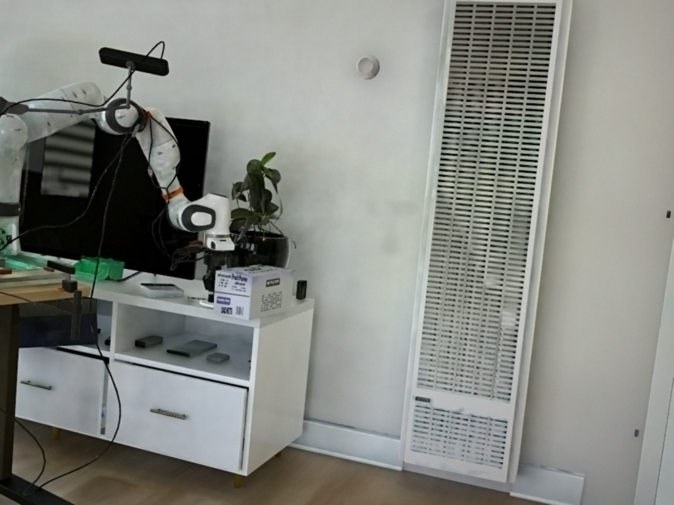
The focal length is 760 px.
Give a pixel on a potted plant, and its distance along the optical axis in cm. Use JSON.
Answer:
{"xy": [258, 244], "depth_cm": 262.5}

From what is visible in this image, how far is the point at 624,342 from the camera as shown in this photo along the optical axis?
2.600m

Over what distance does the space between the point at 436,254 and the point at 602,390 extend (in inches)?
29.23

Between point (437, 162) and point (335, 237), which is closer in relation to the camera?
point (437, 162)

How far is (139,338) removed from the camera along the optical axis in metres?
2.757

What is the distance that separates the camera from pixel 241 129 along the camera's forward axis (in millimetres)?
2978

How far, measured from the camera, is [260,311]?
242.5cm

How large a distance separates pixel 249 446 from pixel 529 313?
102.4cm

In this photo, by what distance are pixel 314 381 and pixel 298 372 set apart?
19.4cm

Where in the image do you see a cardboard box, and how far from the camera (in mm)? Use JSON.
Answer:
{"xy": [262, 281], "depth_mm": 2409}

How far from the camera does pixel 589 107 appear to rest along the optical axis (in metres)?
2.573

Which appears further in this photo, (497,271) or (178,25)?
(178,25)

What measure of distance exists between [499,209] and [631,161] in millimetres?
469

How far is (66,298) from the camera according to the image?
2.090 m

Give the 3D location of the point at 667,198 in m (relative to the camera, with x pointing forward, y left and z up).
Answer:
(2.521, -1.089, 0.179)

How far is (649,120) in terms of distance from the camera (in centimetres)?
251.9

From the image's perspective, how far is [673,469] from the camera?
8.463 feet

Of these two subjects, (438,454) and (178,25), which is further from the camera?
(178,25)

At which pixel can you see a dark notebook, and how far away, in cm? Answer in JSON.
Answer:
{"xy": [190, 347], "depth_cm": 274.5}

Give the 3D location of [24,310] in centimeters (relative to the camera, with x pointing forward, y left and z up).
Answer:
(285.9, 116.8, -21.8)
